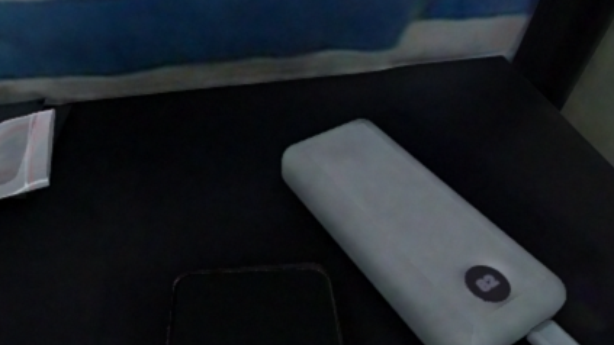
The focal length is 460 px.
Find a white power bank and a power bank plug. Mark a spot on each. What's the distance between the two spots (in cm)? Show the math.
White power bank: at (457, 316), depth ≈ 19.2 cm
Power bank plug: at (553, 335), depth ≈ 19.7 cm
Offset across the image ≈ 4.5 cm
Depth offset = 19.7 − 19.2 = 0.5 cm
Total distance = √(offset across the image² + depth offset²) = √(4.5² + 0.5²) = 4.5 cm
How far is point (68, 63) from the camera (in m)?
0.324
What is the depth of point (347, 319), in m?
0.226
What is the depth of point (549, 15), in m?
0.332
